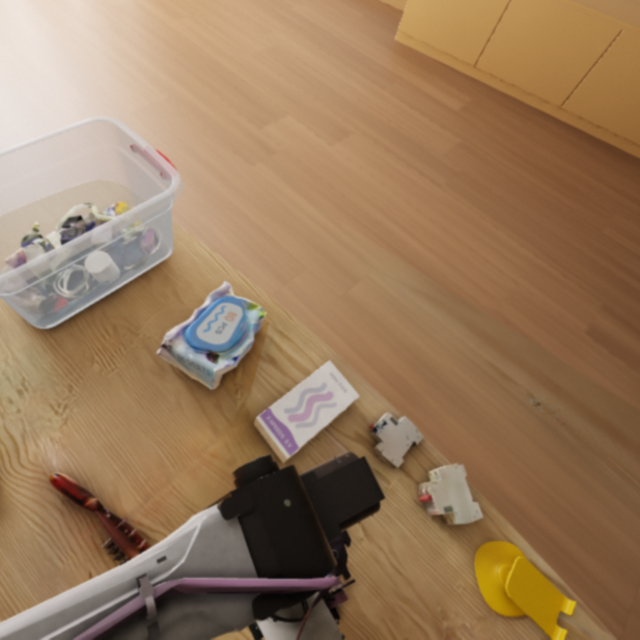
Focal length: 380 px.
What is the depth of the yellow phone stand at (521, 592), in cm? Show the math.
Actual span ≈ 7.8 cm
Opposite edges: (501, 615), (540, 573)
Span in pixels = √((540 − 501)² + (615 − 573)²) = 57 px
Depth = focal length × actual span ÷ span in pixels = 380 × 7.8 ÷ 57 = 52.0 cm
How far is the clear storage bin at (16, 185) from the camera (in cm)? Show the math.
Actual span ≈ 27.8 cm
Opposite edges: (21, 143), (84, 308)
Span in pixels = √((84 − 21)² + (308 − 143)²) = 177 px
Depth = focal length × actual span ÷ span in pixels = 380 × 27.8 ÷ 177 = 59.7 cm
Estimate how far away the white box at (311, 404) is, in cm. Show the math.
Actual span ≈ 15.9 cm
Opposite edges: (267, 442), (344, 378)
Span in pixels = √((344 − 267)² + (442 − 378)²) = 100 px
Depth = focal length × actual span ÷ span in pixels = 380 × 15.9 ÷ 100 = 60.4 cm
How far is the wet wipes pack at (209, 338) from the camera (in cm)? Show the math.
Actual span ≈ 15.9 cm
Opposite edges: (183, 371), (244, 297)
Span in pixels = √((244 − 183)² + (371 − 297)²) = 96 px
Depth = focal length × actual span ÷ span in pixels = 380 × 15.9 ÷ 96 = 62.9 cm
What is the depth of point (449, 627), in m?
0.507
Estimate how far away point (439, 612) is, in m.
0.514
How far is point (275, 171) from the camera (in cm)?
155.0
